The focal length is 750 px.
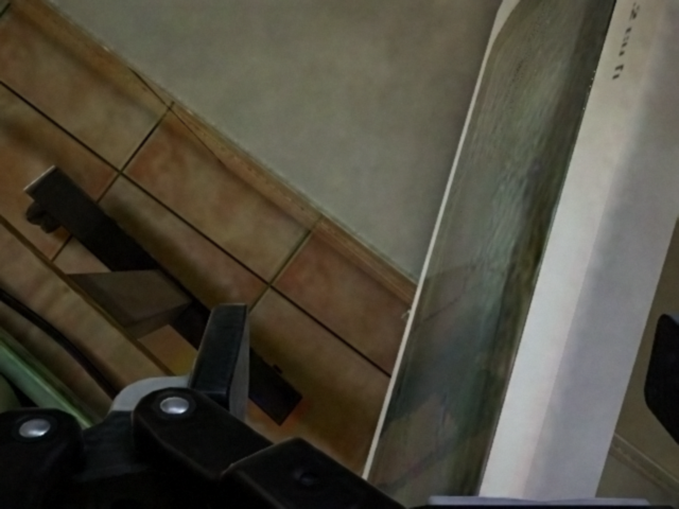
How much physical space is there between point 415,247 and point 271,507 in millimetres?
451

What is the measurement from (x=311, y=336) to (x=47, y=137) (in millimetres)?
634

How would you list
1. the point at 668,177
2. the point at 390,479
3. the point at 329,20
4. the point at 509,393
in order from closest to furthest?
the point at 668,177 < the point at 509,393 < the point at 390,479 < the point at 329,20

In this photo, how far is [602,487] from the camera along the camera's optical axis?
4.102 feet

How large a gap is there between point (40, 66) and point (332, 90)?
1090mm

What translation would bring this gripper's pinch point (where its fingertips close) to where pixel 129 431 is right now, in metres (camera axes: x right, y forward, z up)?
(-0.055, -0.058, -0.011)

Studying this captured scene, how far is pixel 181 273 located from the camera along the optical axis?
1.442 meters

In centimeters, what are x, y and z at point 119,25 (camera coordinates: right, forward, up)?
(-15.3, 51.7, 15.8)

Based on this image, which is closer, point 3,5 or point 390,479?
point 390,479

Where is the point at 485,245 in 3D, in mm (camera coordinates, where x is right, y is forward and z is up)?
(64, 325, 4)

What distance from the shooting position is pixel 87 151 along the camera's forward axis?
143.0 centimetres

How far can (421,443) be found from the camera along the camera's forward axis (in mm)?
342

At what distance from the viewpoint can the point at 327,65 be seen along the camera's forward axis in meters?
0.525

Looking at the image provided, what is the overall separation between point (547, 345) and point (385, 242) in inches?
11.66

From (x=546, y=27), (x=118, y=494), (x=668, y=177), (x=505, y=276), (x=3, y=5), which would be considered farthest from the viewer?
(x=3, y=5)

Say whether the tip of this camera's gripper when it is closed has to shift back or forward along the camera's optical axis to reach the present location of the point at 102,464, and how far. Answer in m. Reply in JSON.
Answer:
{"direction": "back", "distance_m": 0.067}

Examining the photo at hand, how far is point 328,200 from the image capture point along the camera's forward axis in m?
0.526

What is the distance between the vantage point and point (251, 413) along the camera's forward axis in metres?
1.452

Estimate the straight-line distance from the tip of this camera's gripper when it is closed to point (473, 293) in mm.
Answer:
157

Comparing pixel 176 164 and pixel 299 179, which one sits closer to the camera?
pixel 299 179

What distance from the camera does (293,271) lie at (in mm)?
1452

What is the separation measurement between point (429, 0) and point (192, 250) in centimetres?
99.4

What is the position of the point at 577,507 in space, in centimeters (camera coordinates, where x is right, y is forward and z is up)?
(3.0, 9.5, -3.2)

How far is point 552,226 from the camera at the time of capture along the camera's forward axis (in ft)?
0.849

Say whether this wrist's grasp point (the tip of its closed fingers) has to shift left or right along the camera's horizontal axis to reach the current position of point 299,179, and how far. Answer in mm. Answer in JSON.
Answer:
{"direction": "left", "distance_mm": 51}

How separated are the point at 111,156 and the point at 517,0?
1.154m

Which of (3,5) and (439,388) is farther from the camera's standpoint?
(3,5)
